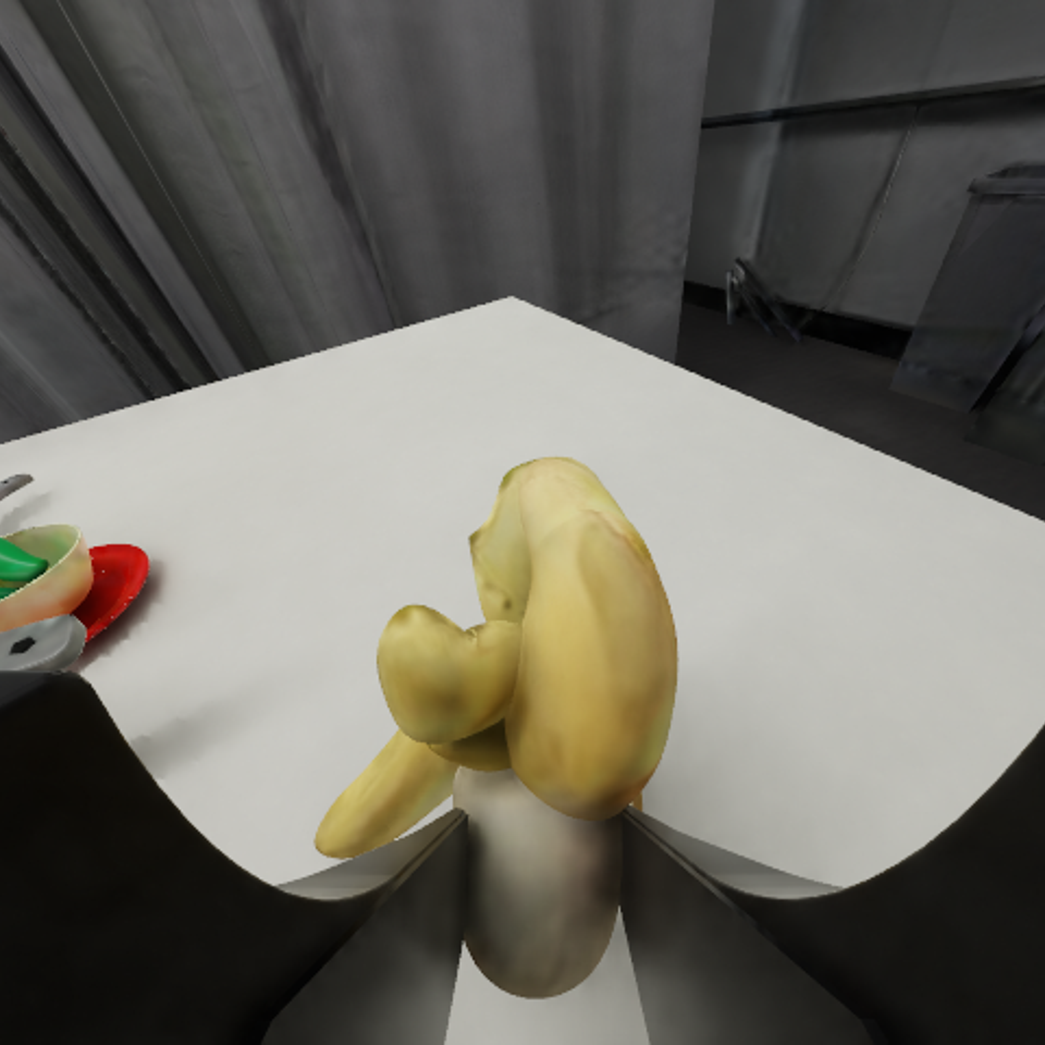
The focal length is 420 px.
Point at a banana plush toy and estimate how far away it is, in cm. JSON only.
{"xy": [560, 558], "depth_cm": 9.2}
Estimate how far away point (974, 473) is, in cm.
133.8
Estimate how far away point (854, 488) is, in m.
0.264
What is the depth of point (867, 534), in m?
0.237
